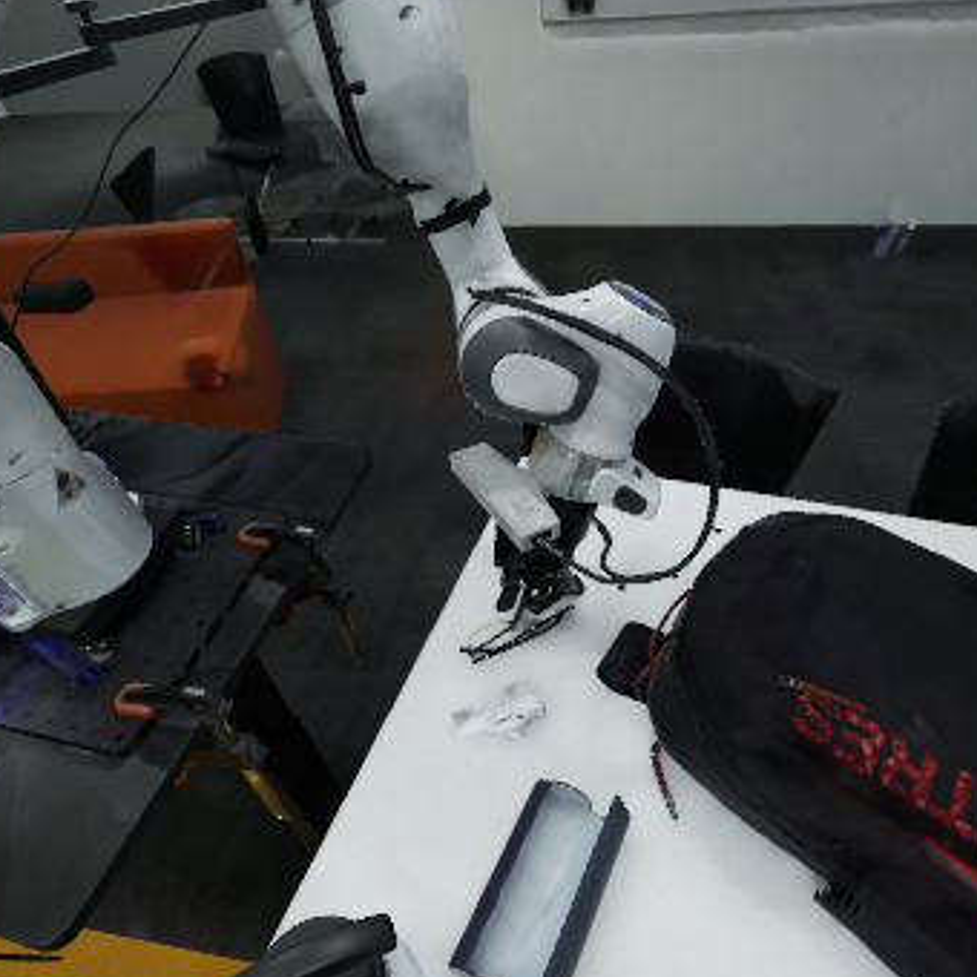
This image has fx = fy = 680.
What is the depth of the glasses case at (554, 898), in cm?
54.2
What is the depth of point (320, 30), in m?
0.38
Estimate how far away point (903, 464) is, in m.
1.99
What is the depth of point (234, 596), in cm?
71.4
